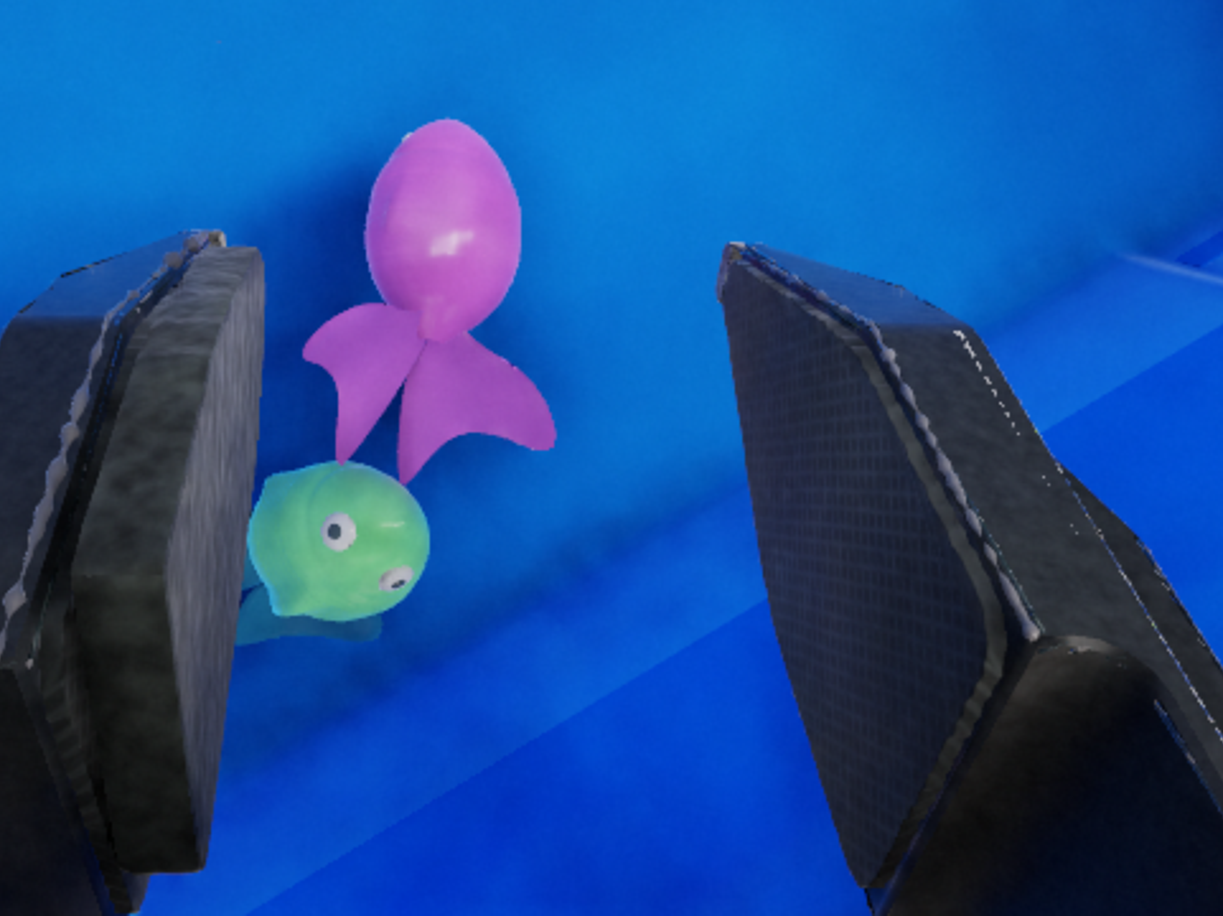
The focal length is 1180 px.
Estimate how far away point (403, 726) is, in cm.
15.1
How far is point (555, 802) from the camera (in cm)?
12.6
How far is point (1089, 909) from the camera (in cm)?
6.0
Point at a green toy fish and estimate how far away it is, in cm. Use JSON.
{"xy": [367, 550], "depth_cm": 10.9}
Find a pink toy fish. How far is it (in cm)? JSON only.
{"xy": [433, 174], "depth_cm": 11.5}
